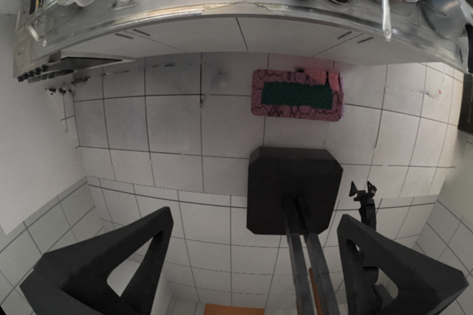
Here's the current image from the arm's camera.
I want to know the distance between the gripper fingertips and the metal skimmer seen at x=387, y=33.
39 cm.

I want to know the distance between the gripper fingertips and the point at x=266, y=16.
44 cm.

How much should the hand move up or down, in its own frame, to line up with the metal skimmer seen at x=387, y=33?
Up 17 cm.

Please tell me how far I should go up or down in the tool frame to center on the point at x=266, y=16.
Up 19 cm.

